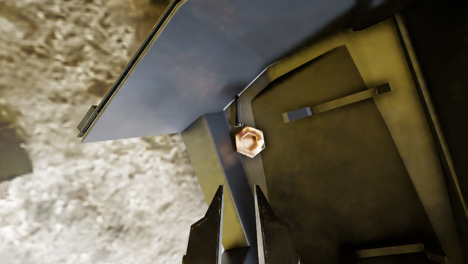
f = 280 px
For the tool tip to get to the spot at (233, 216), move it 0.003 metres to the left, 0.063 metres down and 0.039 metres forward.
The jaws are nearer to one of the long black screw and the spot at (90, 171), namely the long black screw.
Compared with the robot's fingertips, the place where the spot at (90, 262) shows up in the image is lower.
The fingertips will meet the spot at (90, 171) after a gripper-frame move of 0.124 metres to the left, 0.046 metres down and 0.072 metres forward.
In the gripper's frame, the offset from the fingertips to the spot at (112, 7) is 0.096 metres to the left, 0.076 metres up and 0.117 metres forward.
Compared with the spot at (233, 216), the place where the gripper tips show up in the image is higher.
